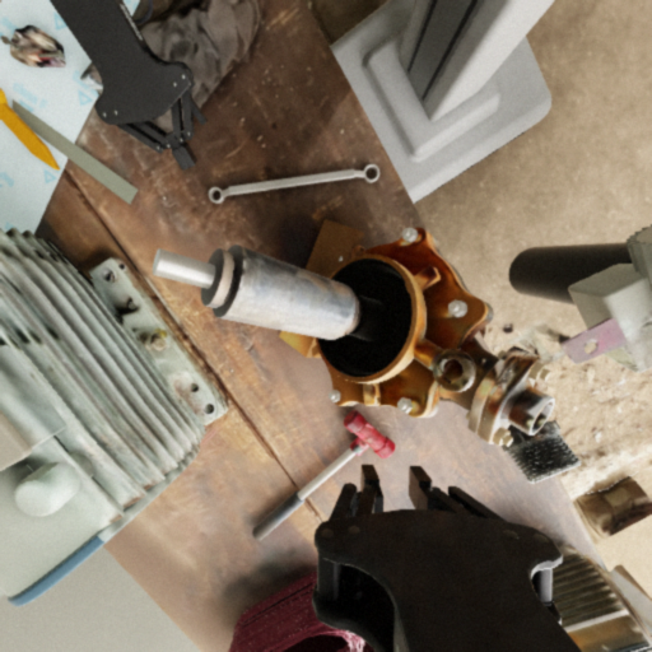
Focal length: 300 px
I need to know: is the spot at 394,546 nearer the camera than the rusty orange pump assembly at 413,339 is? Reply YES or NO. YES
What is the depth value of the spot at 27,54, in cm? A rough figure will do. I'd estimate 37 cm.
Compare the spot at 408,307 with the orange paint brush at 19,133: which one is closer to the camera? The spot at 408,307, I think.
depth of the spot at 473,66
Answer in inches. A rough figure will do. I'd estimate 23 in.
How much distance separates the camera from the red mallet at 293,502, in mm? Its depth is about 487 mm.
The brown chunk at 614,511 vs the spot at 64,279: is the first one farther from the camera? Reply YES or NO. YES
